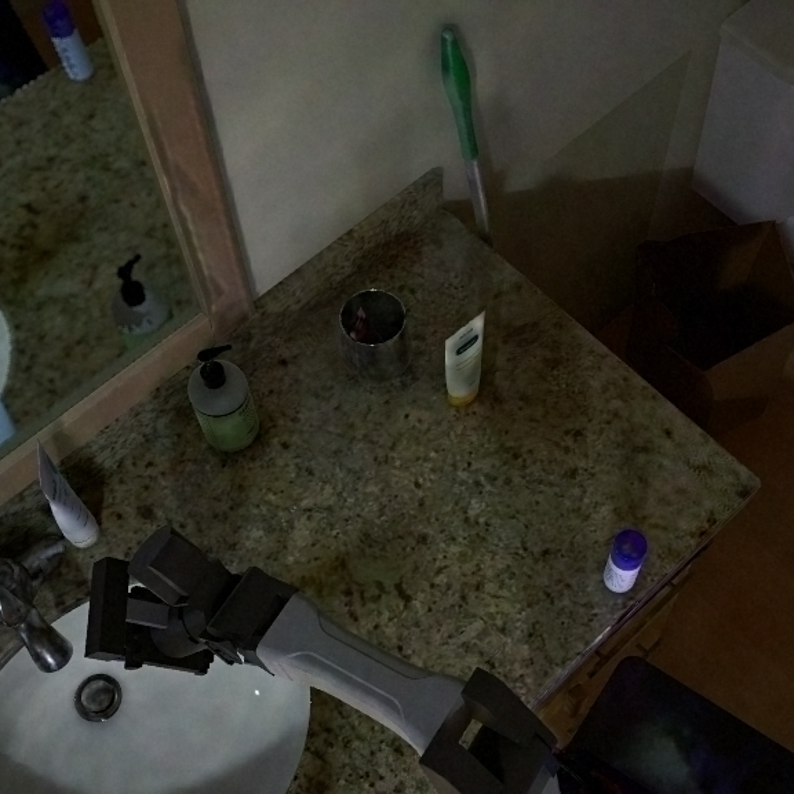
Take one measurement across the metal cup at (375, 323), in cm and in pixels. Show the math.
Physical size: about 11.6 cm
Edge pixels: (375, 289), (375, 384)
Apparent size = 384 - 289 = 95 px
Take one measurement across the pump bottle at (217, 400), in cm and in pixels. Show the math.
Physical size: about 6.4 cm
Edge pixels: (194, 408), (249, 390)
Apparent size = sqrt((249 - 194)^2 + (408 - 390)^2) = 58 px
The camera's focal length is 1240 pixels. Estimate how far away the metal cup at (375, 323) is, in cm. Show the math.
Depth = focal length * physical size / apparent size = 1240 * 11.6 / 95 = 151.4 cm
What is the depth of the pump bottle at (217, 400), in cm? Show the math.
Depth = focal length * physical size / apparent size = 1240 * 6.4 / 58 = 136.8 cm
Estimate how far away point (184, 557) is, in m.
1.104
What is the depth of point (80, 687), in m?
1.518
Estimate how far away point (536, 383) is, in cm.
154.1
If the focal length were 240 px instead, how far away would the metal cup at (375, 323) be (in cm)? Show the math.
Depth = focal length * physical size / apparent size = 240 * 11.6 / 95 = 29.3 cm
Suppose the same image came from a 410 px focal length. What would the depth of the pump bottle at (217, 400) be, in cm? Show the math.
Depth = focal length * physical size / apparent size = 410 * 6.4 / 58 = 45.2 cm
